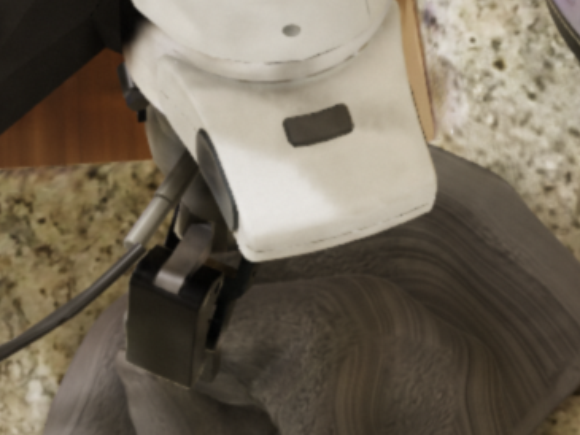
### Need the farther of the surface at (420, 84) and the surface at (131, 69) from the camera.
surface at (420, 84)

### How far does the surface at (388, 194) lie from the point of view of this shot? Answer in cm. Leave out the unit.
53.6

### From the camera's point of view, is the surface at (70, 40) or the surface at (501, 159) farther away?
surface at (501, 159)

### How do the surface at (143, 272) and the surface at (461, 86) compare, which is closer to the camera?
surface at (143, 272)

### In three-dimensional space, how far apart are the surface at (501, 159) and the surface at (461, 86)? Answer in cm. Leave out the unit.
5.2

